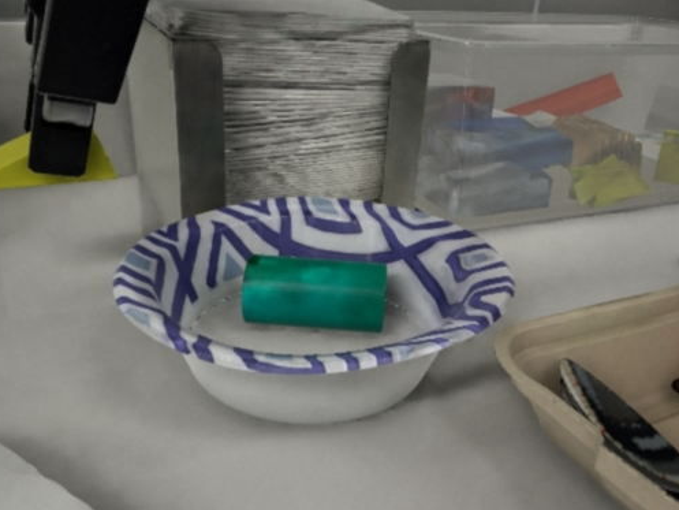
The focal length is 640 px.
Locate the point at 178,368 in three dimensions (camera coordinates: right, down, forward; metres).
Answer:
(-0.064, 0.045, 0.251)

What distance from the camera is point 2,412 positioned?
0.731 feet

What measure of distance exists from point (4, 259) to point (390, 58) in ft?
0.747

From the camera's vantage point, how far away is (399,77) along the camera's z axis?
337 millimetres

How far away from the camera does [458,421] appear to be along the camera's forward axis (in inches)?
9.06

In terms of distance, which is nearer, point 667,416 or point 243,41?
point 667,416

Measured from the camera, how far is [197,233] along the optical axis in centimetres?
28.2

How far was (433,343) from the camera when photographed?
19.2cm

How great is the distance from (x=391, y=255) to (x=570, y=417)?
12.8 cm

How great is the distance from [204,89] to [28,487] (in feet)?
0.636

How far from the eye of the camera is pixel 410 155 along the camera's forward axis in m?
0.360

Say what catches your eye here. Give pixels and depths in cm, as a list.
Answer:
- green cylindrical block (319, 305): 26.2 cm
- napkins (258, 7): 31.0 cm

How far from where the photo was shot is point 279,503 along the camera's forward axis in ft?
0.628

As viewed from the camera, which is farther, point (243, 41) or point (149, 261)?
point (243, 41)

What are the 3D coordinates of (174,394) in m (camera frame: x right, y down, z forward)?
(-0.061, 0.052, 0.236)

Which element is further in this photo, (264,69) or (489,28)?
(489,28)

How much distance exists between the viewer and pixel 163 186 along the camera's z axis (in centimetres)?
36.0

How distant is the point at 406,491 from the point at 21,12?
15.28 inches
